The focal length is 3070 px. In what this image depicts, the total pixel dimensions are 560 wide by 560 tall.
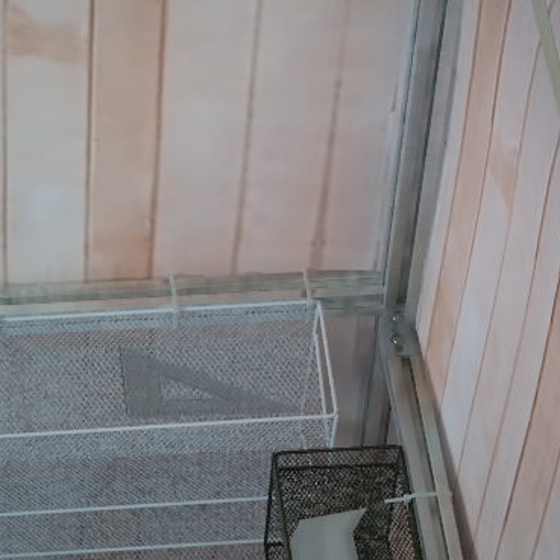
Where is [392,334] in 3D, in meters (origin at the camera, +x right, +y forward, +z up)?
(0.097, 2.645, -0.047)

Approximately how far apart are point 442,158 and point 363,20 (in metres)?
0.15

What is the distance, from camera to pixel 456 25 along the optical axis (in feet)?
7.74

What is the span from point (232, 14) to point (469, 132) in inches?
8.14

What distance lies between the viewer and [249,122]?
8.130ft

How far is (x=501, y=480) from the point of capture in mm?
2412

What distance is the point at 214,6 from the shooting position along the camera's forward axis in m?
2.38

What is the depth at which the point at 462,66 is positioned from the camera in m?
2.39

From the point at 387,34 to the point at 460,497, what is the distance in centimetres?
40.5

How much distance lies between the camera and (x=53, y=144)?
8.126 feet

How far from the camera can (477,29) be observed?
7.630 feet

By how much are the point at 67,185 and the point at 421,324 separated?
33.7cm

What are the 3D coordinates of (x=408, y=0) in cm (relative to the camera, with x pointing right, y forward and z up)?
(10.0, 238.3, 21.7)

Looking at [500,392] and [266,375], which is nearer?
[500,392]

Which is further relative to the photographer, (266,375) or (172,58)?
(266,375)

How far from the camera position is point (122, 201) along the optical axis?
2.54 m

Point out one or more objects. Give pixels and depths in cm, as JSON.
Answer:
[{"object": "grey set square", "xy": [144, 389], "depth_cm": 259.0}, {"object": "black wire basket", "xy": [413, 530], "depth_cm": 253.5}, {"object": "white wire basket shelf", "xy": [255, 497], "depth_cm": 262.3}]
